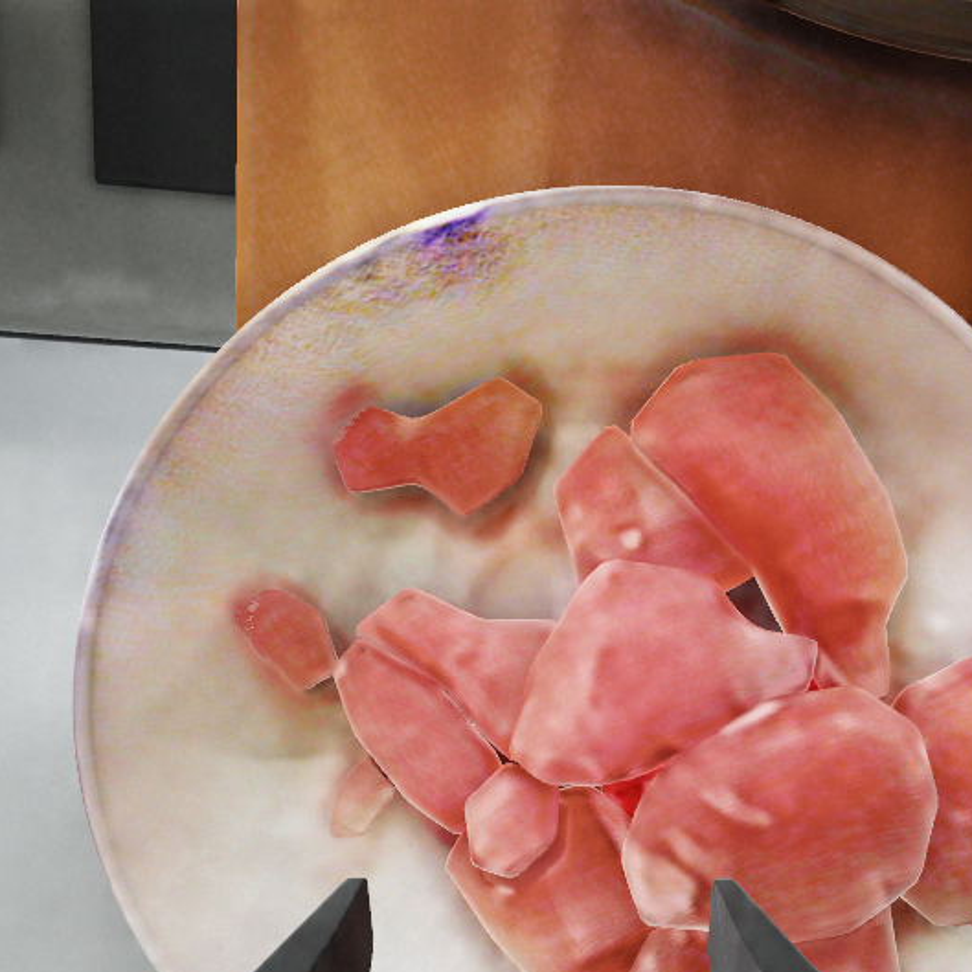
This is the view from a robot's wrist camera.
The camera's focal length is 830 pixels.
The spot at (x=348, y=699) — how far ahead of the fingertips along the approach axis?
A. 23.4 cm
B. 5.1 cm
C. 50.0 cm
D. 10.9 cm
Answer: B
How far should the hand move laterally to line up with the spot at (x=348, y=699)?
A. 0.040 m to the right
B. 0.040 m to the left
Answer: B
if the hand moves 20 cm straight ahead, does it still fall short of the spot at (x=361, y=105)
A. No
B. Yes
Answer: A
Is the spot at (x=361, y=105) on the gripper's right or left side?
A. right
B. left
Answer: B
